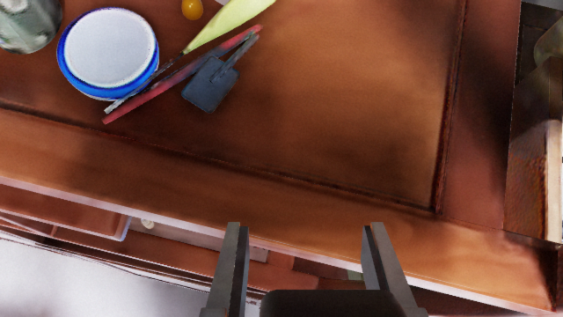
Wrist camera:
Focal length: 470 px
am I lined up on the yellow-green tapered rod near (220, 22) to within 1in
no
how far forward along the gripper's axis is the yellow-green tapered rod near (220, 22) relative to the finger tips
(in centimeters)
~10.6cm
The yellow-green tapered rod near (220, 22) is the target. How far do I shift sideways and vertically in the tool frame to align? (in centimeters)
left 3.9cm and up 5.1cm
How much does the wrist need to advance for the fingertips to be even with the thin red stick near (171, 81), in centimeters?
~8.6cm
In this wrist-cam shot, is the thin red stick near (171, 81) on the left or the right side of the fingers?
left
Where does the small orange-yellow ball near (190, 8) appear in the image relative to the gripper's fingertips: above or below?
above
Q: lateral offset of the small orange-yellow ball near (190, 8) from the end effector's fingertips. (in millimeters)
left 54mm
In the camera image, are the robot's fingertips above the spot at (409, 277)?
yes
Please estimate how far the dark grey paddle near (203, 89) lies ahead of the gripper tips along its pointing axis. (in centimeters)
~8.2cm
